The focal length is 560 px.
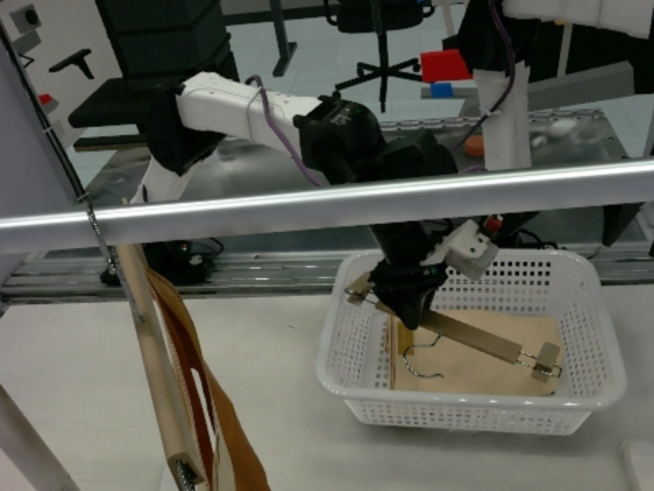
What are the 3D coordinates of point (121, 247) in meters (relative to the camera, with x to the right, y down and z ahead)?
(-0.134, 0.001, 0.377)

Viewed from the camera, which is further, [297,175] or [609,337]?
[297,175]

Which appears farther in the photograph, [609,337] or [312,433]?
[312,433]

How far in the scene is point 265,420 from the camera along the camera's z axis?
0.764 meters

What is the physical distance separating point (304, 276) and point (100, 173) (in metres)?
0.691

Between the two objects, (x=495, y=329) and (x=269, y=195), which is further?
(x=495, y=329)

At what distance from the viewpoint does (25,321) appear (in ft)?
3.285

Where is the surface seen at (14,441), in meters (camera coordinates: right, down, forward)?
(-0.212, 0.133, 0.393)

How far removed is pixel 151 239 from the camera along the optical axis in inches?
10.63

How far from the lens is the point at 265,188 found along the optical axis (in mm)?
1233

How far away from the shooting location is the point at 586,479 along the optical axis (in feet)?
2.081

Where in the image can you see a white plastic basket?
(567, 281)

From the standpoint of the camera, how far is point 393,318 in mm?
835

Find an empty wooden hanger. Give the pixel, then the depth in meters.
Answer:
[485,344], 0.673 meters

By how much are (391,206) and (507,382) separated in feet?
1.879

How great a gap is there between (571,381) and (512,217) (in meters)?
0.240

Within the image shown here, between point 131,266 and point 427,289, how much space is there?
36.4cm

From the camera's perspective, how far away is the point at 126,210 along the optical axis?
26.9 cm

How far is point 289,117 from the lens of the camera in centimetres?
61.4
